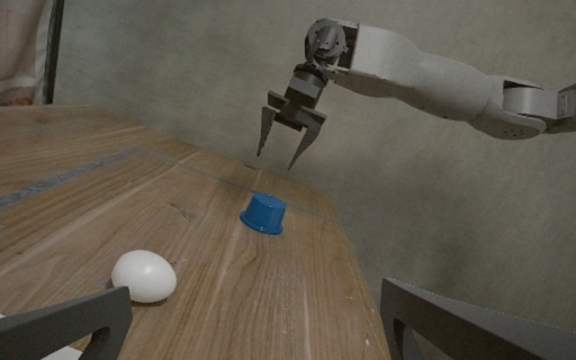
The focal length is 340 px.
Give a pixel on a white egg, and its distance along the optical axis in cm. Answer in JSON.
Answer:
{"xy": [133, 268], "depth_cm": 30.1}

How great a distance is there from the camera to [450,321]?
0.073 metres

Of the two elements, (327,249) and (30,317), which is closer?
(30,317)

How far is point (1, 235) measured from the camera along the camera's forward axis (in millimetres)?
332

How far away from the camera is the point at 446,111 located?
63.8cm

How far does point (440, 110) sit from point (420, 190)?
41.3 centimetres

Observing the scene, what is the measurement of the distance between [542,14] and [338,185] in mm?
693

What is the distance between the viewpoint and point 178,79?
92.9 centimetres

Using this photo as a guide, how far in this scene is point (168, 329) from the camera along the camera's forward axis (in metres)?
0.301

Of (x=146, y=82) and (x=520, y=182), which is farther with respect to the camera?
(x=520, y=182)

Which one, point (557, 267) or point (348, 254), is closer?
point (348, 254)

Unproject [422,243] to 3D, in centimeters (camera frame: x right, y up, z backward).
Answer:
(41.0, -19.4, -104.3)

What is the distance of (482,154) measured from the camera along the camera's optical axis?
97.9cm

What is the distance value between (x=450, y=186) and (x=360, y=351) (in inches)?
29.95

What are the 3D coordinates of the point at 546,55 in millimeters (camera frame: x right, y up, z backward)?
(692, 333, -917)

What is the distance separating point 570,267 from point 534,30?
720 mm

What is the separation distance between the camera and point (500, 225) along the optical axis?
1.030 m

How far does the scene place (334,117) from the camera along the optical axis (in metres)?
0.954
